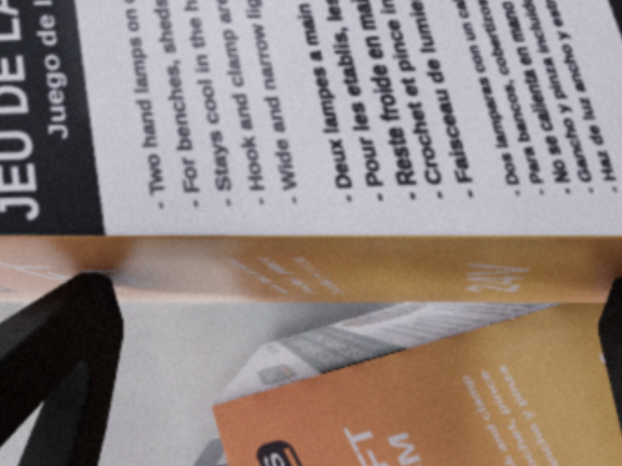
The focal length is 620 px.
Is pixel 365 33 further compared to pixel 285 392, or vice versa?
pixel 285 392

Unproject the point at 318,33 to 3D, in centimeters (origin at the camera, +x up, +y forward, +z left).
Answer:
(2.5, 7.9, -0.1)

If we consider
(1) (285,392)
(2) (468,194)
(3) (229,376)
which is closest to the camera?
(2) (468,194)

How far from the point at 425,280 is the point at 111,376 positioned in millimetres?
52

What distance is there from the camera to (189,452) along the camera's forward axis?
0.260 metres

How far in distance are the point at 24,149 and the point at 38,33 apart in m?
0.016

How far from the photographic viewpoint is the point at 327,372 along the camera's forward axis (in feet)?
0.512

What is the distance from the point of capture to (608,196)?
0.240 ft

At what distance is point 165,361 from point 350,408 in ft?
0.418

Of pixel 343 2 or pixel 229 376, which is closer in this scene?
pixel 343 2

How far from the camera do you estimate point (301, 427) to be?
0.156 m

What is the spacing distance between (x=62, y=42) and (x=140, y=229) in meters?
0.027

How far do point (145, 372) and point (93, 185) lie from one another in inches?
7.93

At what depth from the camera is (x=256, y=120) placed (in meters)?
0.077

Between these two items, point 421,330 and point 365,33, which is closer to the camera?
point 365,33

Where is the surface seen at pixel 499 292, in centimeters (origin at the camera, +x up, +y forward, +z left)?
(-1.1, 11.2, -3.4)

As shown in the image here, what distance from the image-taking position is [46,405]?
0.091 metres

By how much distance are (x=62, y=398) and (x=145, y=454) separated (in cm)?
18.5

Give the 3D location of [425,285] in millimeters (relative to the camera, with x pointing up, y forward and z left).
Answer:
(-9, 105, -19)

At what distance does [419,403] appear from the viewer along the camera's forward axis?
0.155 metres

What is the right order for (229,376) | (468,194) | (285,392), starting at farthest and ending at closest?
(229,376), (285,392), (468,194)

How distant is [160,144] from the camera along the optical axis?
7.6 cm

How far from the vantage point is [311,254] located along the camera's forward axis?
0.082m
